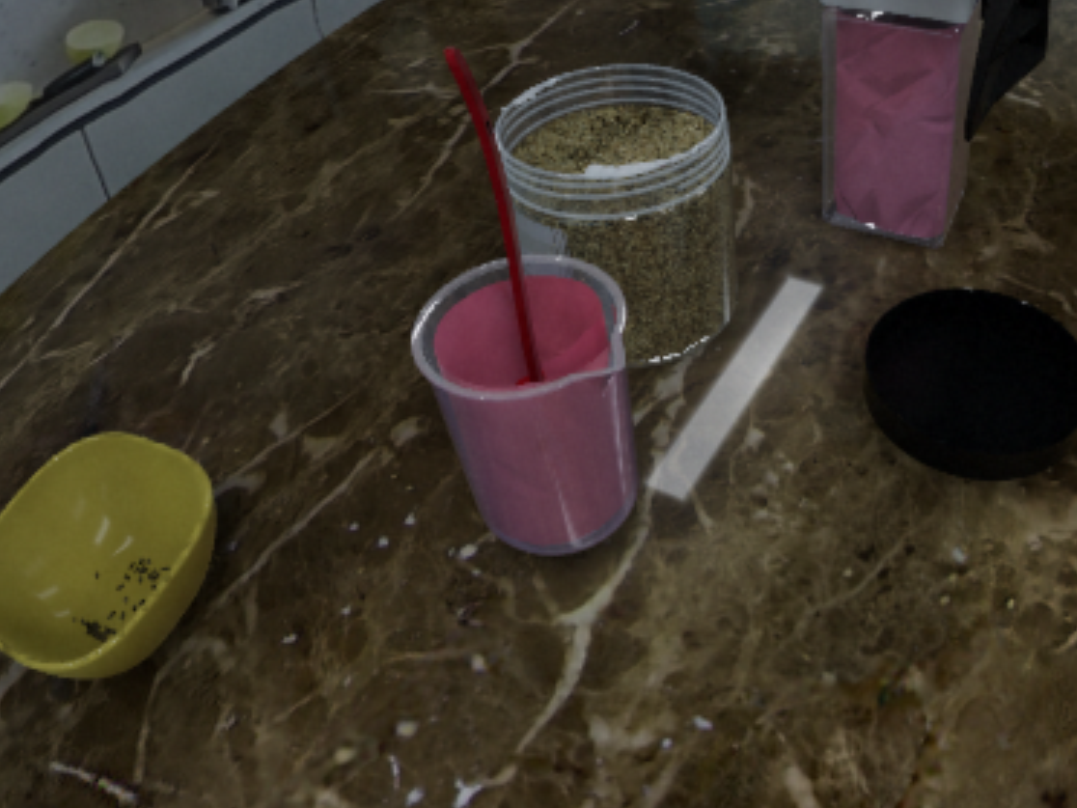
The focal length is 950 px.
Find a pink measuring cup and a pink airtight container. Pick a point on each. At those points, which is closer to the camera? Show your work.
Pink measuring cup: pixel (545, 435), depth ≈ 26.0 cm
Pink airtight container: pixel (881, 140), depth ≈ 35.3 cm
Depths: 26.0 < 35.3
Closer: pink measuring cup
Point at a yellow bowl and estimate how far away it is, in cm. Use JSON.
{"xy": [59, 545], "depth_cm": 32.9}
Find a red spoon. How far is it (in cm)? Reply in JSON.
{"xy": [467, 88], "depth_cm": 24.0}
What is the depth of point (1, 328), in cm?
46.7
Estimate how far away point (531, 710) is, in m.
0.277
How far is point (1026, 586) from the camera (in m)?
0.274
